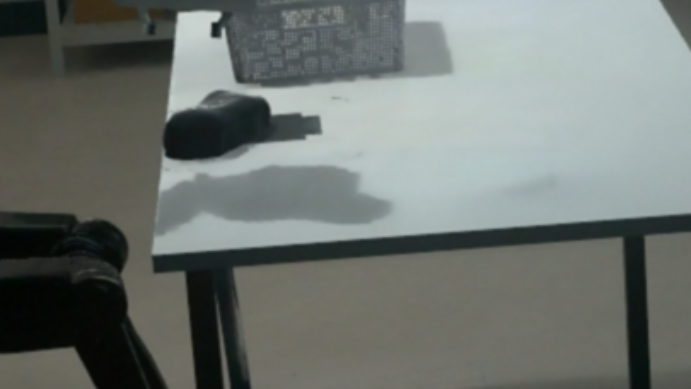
How far into the scene is the grey container at [270, 55], counting from the camera? No need to be exact. -> 431 centimetres
Is it more than 200 centimetres from the camera to the black pencil case at [246, 120]? -> Yes
Less than 870 centimetres between the lens and the spot at pixel [249, 284]? -> Yes
the depth at the spot at pixel [352, 319]? No need to be exact. -> 551 centimetres
How far does the spot at pixel [367, 383] lie from the point of view of this shot? No need to be exact. -> 517 centimetres
What's nearer the camera in this picture, the spot at pixel [215, 321] or the spot at pixel [553, 318]? -> The spot at pixel [215, 321]
